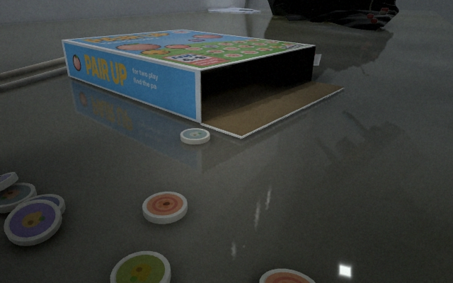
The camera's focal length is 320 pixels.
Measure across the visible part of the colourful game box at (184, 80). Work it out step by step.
Physical size: about 23.6 cm
Edge pixels: (66, 66), (326, 97)
Size in the image = sqrt((326 - 66)^2 + (97 - 66)^2) = 262 px
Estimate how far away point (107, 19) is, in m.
0.95
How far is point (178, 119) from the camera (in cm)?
21.5
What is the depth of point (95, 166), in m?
0.15
